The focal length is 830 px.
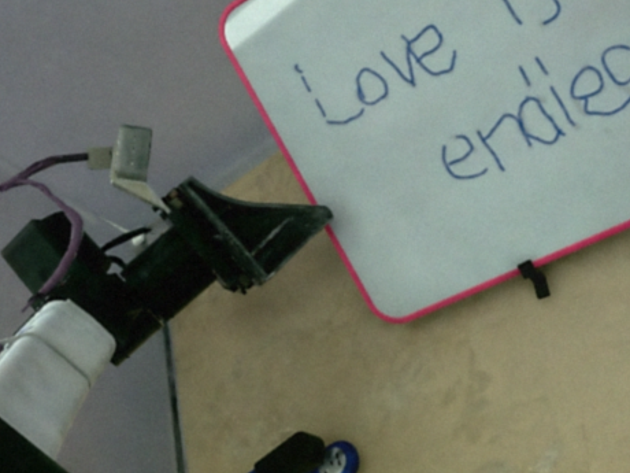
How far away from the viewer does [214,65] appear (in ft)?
2.92

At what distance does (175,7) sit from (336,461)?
0.46m

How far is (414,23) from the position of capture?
62.5 centimetres

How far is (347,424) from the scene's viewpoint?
71.6 cm

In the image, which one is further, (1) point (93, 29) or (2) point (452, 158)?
(1) point (93, 29)

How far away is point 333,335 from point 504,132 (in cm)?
25.6

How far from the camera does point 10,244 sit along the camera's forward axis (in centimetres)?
63.0

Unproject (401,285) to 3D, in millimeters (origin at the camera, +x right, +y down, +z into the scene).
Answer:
(72, 41, 691)

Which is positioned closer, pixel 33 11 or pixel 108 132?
pixel 33 11

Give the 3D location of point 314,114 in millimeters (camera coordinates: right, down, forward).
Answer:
(-1, -99, 674)

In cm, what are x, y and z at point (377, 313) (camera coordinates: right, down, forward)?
(5.3, 6.5, 70.5)

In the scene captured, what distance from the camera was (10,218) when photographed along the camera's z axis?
875mm

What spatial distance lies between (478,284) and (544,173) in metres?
0.10

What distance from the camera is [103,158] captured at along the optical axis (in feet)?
2.18

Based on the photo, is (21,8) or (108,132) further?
(108,132)

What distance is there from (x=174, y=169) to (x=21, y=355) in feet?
1.79

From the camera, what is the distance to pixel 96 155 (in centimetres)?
66.2

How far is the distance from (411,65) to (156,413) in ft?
1.60

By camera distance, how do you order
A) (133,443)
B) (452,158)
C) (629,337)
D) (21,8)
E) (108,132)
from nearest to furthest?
(629,337)
(452,158)
(21,8)
(133,443)
(108,132)

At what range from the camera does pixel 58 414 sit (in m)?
0.45

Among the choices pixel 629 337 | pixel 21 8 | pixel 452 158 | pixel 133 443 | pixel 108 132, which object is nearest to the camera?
pixel 629 337

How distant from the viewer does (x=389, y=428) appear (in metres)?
0.69

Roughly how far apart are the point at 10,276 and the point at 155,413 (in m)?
0.21
